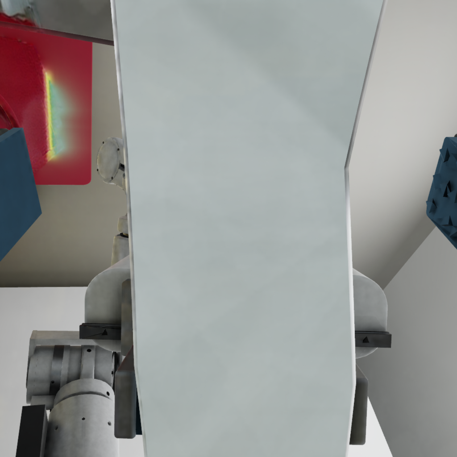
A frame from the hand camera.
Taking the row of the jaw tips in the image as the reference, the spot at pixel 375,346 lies below it.
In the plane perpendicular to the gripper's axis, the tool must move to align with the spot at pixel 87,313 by 7.5 centimetres left and 11.3 centimetres down.
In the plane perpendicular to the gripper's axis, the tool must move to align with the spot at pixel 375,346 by 7.5 centimetres right and 12.5 centimetres down.
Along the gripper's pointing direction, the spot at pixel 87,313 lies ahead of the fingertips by 8.9 centimetres.
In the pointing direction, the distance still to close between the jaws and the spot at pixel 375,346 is 7.8 centimetres.
